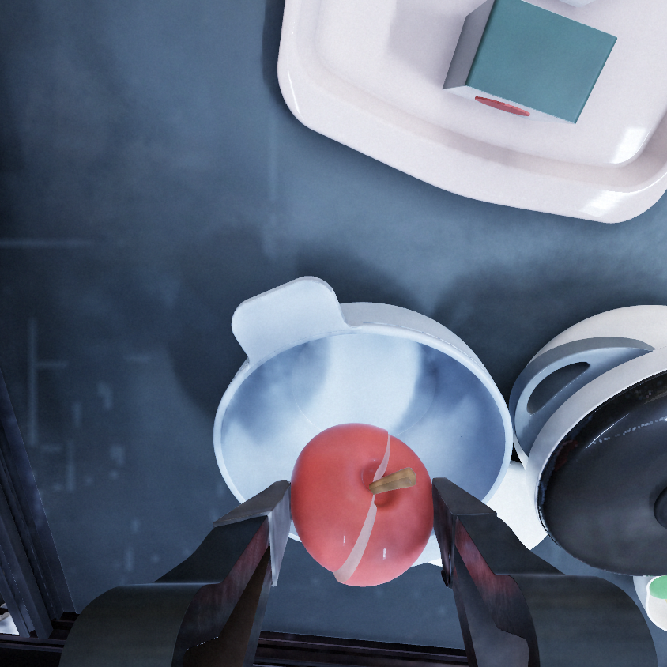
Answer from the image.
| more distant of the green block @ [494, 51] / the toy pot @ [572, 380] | The toy pot. |
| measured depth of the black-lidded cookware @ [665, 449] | 13.4cm. |
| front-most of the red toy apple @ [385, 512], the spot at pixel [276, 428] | The red toy apple @ [385, 512]. |
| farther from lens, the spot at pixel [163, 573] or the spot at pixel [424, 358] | The spot at pixel [163, 573]. |
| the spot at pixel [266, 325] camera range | 13.9cm. |
